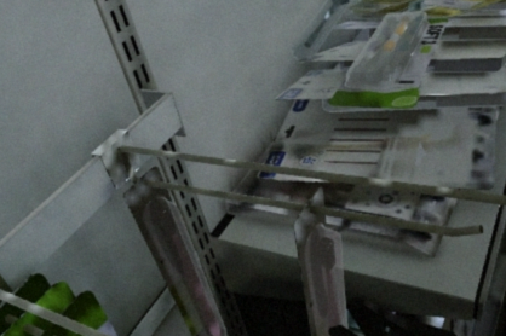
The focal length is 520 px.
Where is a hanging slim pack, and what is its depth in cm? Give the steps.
Pixel: (199, 311)
Endpoints: (159, 270), (195, 252)
Span in the image = sqrt((195 - 159)^2 + (270 - 252)^2) = 40 px
True span ≈ 3.4 cm
Depth = focal length * true span / span in the image = 520 * 3.4 / 40 = 44.2 cm
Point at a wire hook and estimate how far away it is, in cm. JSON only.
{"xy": [118, 158], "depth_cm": 38.9}
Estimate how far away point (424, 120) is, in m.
0.58
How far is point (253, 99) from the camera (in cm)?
60.7
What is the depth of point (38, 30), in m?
0.35
